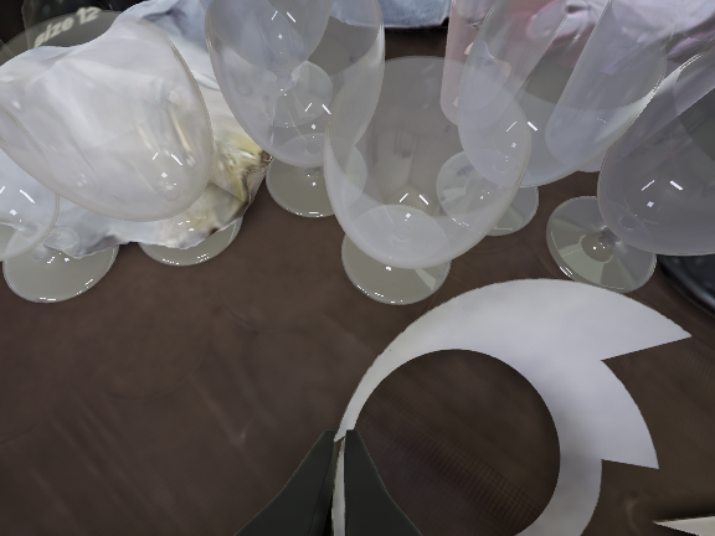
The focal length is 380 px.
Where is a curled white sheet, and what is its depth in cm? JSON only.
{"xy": [564, 346], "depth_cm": 13.4}
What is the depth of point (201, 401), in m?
0.20
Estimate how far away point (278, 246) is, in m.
0.23
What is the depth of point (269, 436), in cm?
19.4
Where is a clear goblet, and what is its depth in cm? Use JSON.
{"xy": [462, 133], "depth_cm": 17.6}
